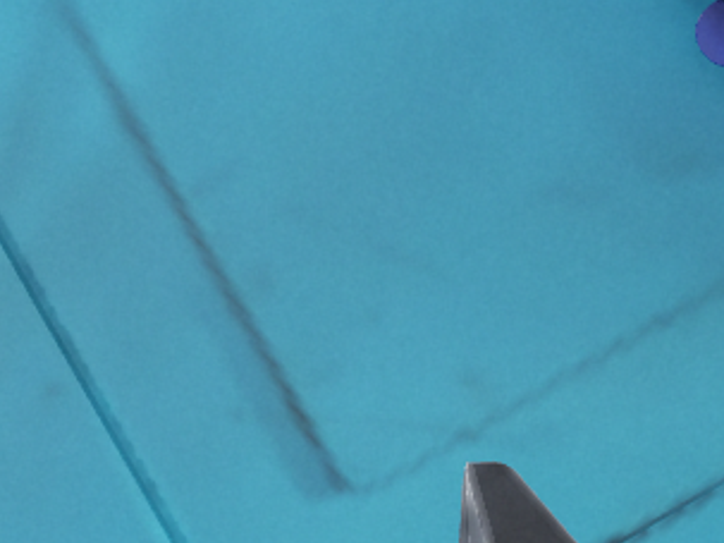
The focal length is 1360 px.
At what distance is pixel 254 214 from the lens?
0.159 metres

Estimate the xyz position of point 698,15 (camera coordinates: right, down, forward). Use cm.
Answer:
(4.0, -3.0, 16.1)

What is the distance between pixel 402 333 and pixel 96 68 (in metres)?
0.048

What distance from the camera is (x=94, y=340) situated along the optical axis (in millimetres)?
158

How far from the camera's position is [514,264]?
15.9 cm

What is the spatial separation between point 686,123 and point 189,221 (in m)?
0.059

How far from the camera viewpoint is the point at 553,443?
15.7cm

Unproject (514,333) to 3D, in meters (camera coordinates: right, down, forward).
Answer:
(0.018, 0.007, 0.158)

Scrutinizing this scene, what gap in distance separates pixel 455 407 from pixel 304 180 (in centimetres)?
3.2

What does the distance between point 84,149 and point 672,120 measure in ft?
0.227

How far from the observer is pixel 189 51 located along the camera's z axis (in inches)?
6.33

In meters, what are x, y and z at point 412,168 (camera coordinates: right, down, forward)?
(0.006, -0.012, 0.160)

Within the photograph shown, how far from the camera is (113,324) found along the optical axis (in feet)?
0.520

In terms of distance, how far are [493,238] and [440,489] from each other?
0.030 metres

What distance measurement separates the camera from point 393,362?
0.518ft

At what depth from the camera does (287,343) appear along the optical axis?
0.158 metres

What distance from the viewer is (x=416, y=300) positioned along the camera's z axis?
0.158m
